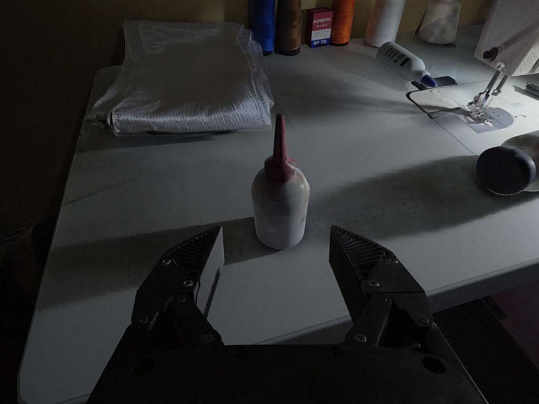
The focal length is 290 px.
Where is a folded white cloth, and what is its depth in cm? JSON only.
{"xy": [161, 66], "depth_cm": 42.7}
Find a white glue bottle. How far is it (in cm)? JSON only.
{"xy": [398, 62], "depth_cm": 47.8}
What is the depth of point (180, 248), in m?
0.16
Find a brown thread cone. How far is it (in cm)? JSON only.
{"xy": [282, 43], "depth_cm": 53.6}
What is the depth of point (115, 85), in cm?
40.0
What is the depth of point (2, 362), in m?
0.85
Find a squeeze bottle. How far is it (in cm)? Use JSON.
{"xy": [277, 221], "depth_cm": 23.1}
